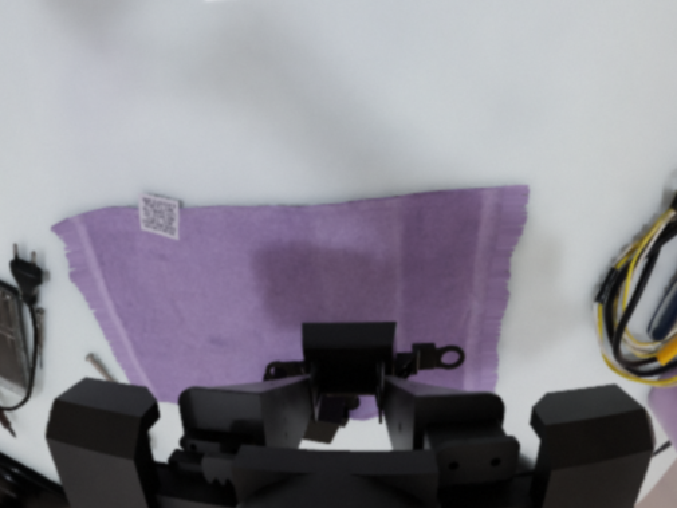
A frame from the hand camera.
Measure how far the spot at (605,97) and the screwdriver set case located at (4,345) are from each other. Answer: Approximately 511mm
Measure how far the blue handled screwdriver located at (668,319) and the spot at (318,130) are from each other. Answer: Approximately 331mm
Measure how far the spot at (566,350) and the spot at (129,252) are from each other. Answer: Approximately 354mm
Measure how far the spot at (530,39) and the spot at (39,90) are from each other. Answer: Approximately 302mm
